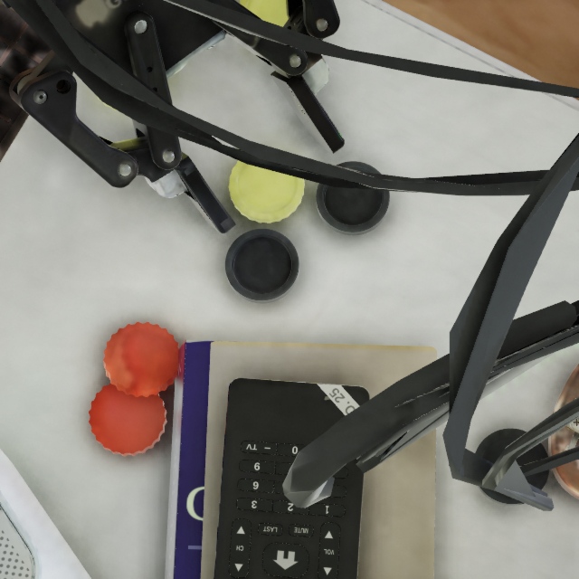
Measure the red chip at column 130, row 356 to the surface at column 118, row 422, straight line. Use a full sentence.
The distance from the red chip at column 130, row 356 to the surface at column 118, row 422 is 2.8 centimeters.
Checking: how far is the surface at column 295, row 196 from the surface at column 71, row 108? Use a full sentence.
The Euclidean distance from the surface at column 295, row 196 to the surface at column 71, row 108 measures 11.1 centimeters.
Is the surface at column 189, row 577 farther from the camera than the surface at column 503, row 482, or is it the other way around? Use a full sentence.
For the surface at column 189, row 577 versus the surface at column 503, row 482, the deeper object is the surface at column 189, row 577.
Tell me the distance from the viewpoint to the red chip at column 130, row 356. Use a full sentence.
From the lens, the red chip at column 130, row 356 is about 86.1 centimeters away.
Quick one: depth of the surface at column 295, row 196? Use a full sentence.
The surface at column 295, row 196 is at a depth of 88.0 centimeters.
